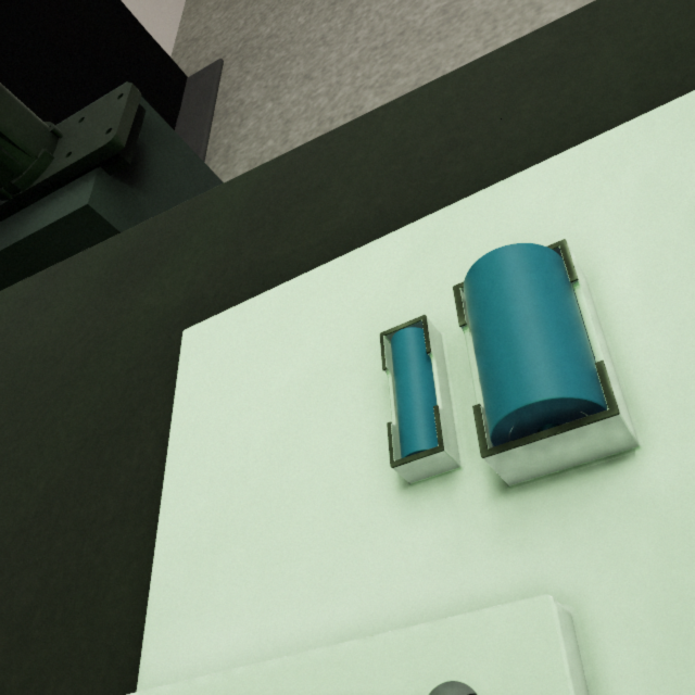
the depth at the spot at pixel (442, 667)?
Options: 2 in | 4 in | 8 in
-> 8 in
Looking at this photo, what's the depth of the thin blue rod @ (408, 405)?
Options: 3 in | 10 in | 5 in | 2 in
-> 10 in
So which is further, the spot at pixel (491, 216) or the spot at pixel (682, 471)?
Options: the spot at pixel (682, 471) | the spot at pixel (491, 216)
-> the spot at pixel (491, 216)
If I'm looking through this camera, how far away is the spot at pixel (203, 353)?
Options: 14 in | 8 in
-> 14 in
